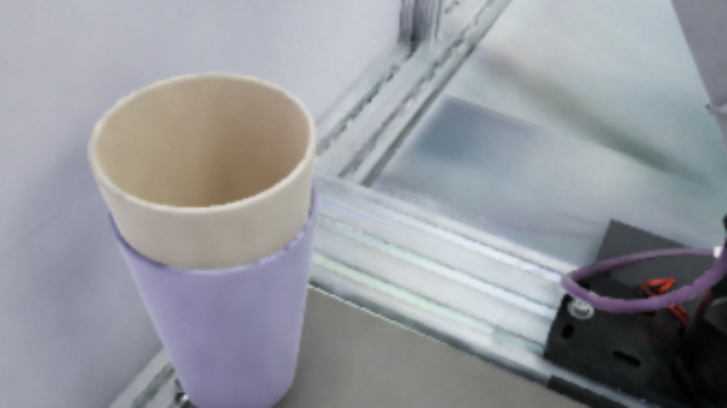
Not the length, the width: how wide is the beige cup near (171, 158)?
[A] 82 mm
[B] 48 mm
[A]
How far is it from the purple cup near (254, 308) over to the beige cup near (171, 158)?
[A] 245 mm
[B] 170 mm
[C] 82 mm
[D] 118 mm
[C]
